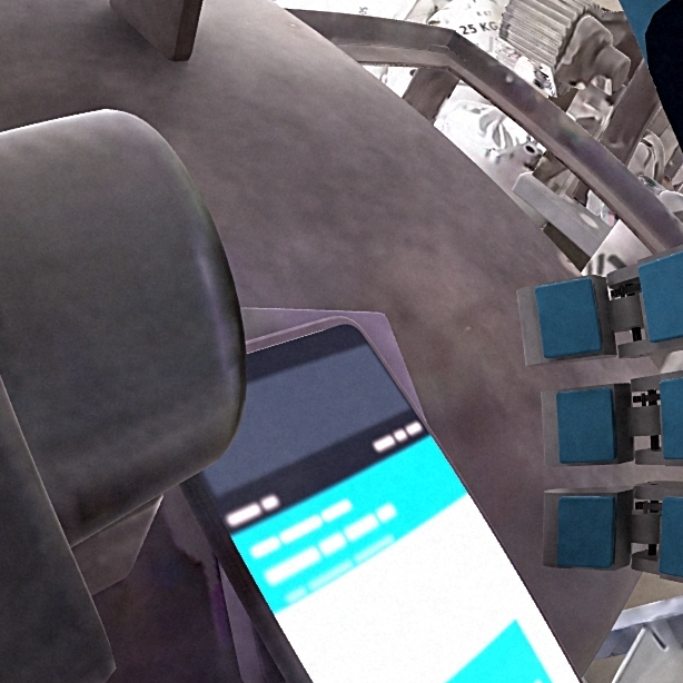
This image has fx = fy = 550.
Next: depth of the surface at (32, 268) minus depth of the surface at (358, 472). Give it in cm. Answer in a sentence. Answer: Depth difference is -10 centimeters.
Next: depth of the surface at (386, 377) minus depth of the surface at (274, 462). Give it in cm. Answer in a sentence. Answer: Depth difference is 3 centimeters.
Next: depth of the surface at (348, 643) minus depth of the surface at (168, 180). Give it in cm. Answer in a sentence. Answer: Depth difference is 6 centimeters.
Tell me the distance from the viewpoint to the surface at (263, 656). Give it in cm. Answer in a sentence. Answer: It's roughly 11 centimeters from the lens.
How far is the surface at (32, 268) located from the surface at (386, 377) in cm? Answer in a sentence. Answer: I'd say 13 centimeters.
